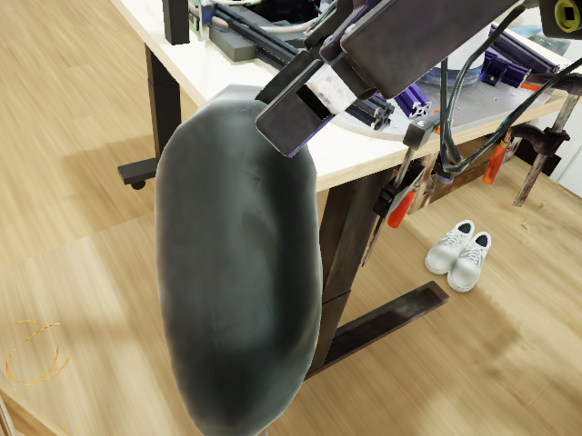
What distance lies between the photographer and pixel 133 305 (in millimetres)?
1309

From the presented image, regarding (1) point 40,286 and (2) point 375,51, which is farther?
(1) point 40,286

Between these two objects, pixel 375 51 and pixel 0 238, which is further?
pixel 0 238

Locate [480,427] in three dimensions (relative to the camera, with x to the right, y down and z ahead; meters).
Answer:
(0.491, 0.543, 1.166)

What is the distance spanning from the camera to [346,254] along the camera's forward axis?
776mm

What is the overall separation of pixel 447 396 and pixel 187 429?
0.68 metres

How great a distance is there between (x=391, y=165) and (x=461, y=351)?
956 mm

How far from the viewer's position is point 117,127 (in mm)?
1912

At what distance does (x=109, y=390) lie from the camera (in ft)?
3.71

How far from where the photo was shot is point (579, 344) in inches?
54.49

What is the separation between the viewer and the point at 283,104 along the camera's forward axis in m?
0.18

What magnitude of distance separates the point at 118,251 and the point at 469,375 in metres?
1.12

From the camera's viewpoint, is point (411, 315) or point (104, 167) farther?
point (104, 167)

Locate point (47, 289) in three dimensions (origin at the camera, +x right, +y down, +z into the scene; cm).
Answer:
(-70.6, 20.7, 131.7)

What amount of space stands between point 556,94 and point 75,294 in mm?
1276

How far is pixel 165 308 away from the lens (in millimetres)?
221

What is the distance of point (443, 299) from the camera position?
4.273ft
